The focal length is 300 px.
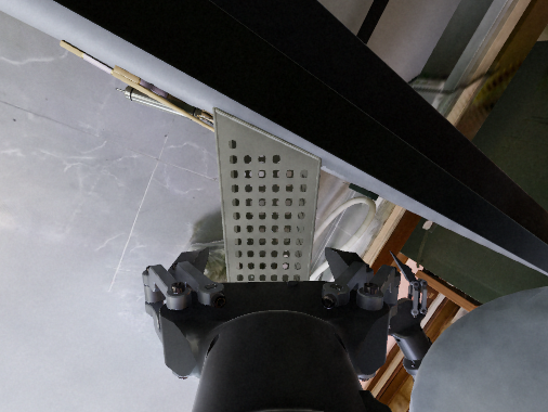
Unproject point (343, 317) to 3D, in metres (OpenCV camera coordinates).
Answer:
(0.025, 0.042, 0.113)

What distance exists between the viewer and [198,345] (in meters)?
0.102

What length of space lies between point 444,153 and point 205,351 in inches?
7.50

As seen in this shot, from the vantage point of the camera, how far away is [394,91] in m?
0.169

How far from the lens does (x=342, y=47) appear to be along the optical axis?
14.5 cm

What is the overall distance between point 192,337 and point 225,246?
0.414 ft

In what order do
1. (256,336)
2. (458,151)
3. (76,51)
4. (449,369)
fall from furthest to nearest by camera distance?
(76,51) > (458,151) > (449,369) > (256,336)

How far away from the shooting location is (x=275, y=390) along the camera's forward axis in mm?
61

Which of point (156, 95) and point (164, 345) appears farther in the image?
point (156, 95)

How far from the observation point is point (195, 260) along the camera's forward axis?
6.99 inches

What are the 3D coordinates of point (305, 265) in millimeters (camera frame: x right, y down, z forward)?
(23, 48, 237)

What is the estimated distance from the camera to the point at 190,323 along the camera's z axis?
4.25 inches

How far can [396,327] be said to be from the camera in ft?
1.708

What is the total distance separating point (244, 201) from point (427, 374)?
148mm

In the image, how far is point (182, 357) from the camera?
0.108 metres

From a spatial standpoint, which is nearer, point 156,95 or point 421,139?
point 421,139
